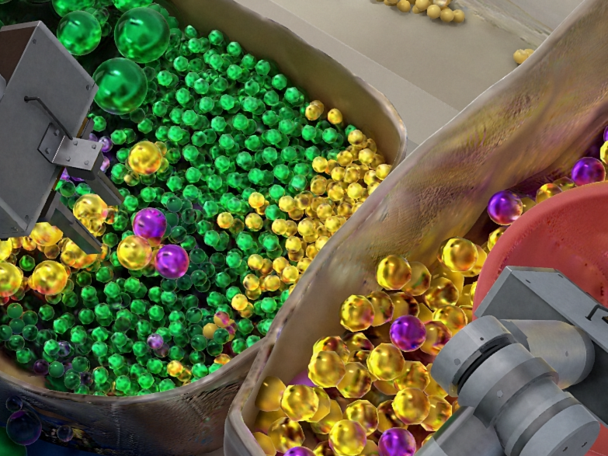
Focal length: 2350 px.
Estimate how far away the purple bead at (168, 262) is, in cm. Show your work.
Actual size ≈ 3.0 cm
Endpoints: (154, 262), (189, 262)
Size in pixels = 189 - 154 = 35 px
Depth = focal length · actual size / size in pixels = 2350 · 3.0 / 35 = 201.4 cm
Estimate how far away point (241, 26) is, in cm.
209.3
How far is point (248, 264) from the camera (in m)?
2.00
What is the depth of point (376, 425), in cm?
186.6
